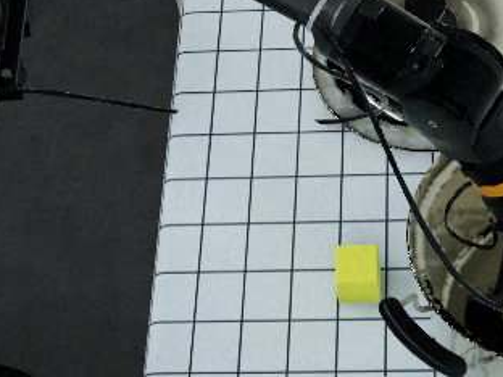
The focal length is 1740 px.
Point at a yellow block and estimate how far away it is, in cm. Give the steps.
Position in the image: (366, 261)
Edges: (357, 244), (357, 302)
Apparent size = 302 − 244 = 58 px
Real size ≈ 4.7 cm
Depth = focal length × real size / apparent size = 1740 × 4.7 / 58 = 141.0 cm
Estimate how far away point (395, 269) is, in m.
1.417
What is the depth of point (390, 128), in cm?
148.2
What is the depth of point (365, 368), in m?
1.365
